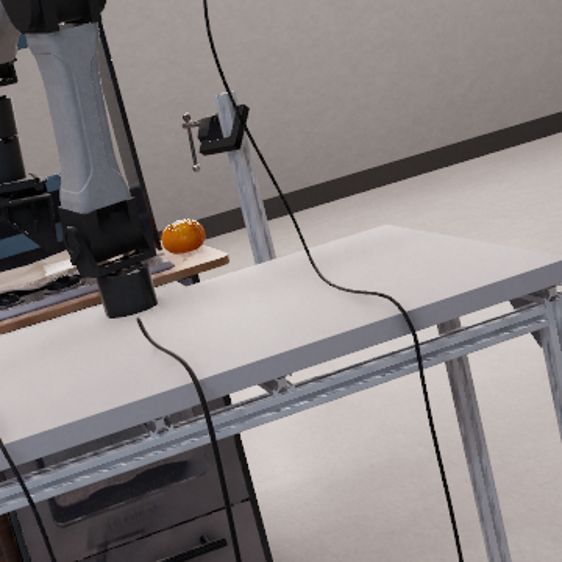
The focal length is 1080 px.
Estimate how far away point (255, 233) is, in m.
1.308
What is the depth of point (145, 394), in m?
0.876
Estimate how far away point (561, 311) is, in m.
0.970
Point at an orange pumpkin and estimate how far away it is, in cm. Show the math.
Location: (178, 231)
Edge pixels: (162, 241), (204, 231)
Size in the image = sqrt((204 - 162)^2 + (241 - 231)^2) = 43 px
Actual size ≈ 6.3 cm
Depth = focal length * actual size / size in the image = 1080 * 6.3 / 43 = 158.2 cm
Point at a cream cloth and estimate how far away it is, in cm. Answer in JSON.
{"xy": [49, 267], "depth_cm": 153.1}
